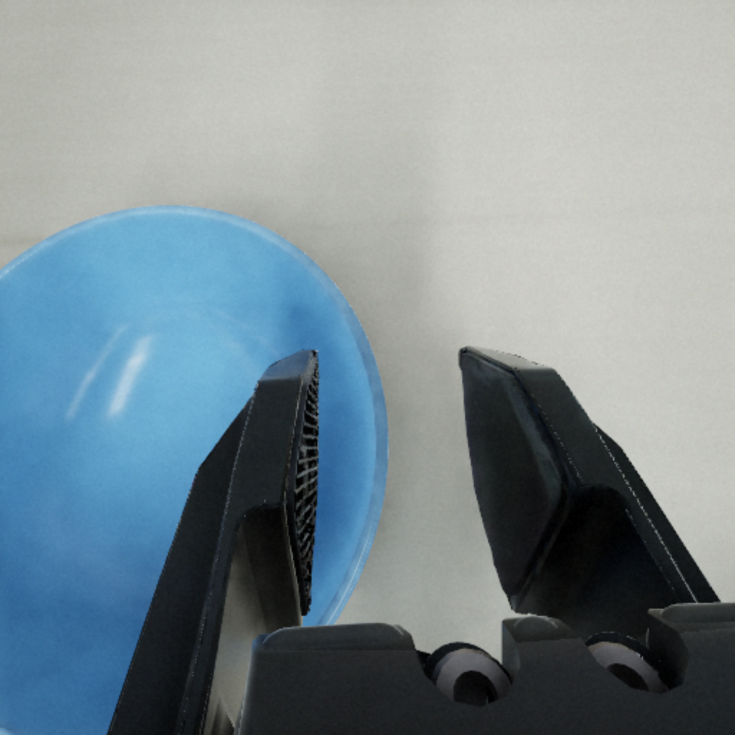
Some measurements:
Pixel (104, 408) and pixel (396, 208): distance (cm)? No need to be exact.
about 13 cm

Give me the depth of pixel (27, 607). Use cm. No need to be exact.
about 13 cm

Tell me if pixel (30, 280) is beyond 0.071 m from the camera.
yes

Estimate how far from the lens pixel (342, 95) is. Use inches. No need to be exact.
about 8 in

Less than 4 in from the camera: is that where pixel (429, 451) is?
no

